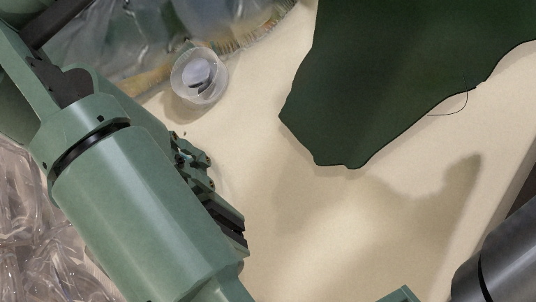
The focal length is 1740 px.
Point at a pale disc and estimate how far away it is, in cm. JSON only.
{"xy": [196, 72], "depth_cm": 136.3}
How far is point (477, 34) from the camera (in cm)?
125.1
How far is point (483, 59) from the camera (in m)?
1.246
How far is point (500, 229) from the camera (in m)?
0.833
